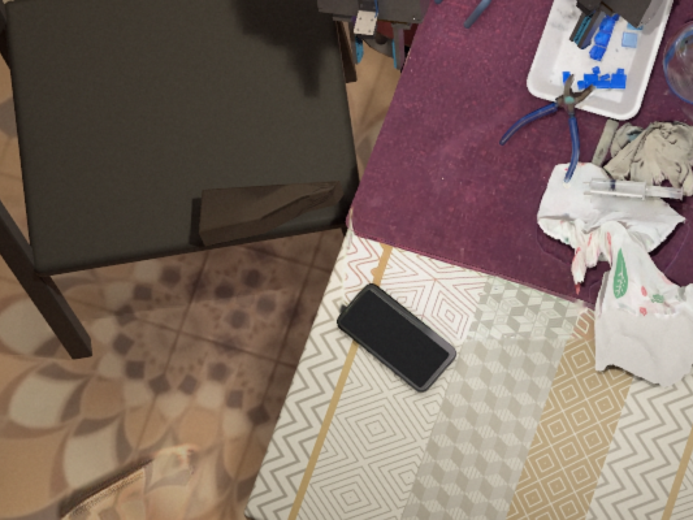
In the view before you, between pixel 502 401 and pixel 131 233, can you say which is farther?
pixel 131 233

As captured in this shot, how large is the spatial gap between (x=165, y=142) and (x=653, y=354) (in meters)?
0.910

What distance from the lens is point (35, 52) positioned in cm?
501.5

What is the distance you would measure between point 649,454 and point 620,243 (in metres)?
0.286

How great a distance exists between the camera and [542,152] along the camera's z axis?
4.534 m

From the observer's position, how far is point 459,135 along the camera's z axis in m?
4.554

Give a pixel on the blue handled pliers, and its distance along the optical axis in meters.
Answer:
(568,102), 4.518 meters

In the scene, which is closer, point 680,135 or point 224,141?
point 680,135

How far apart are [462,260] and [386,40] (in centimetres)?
82.7

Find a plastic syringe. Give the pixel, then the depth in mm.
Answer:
[644, 190], 4470 mm

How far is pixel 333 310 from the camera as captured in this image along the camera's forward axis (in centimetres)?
450.1

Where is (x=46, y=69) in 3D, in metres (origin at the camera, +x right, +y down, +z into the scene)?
(-0.453, -0.287, 5.005)

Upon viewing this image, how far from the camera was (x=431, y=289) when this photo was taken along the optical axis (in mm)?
4495

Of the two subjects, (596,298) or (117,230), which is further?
(117,230)

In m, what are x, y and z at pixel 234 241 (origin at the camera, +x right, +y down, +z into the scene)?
(-0.165, -0.028, 4.903)

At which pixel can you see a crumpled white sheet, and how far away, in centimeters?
[563, 200], 450.7 centimeters

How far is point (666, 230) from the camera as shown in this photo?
4.458 meters

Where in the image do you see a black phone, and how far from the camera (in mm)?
(397, 337), 4468 mm

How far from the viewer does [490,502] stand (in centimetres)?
439.9

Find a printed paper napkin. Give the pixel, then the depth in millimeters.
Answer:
[644, 321], 4432 millimeters

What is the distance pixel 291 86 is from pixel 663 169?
70.6cm

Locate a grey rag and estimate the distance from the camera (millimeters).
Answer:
(679,150), 4487 millimeters

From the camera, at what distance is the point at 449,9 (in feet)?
15.126
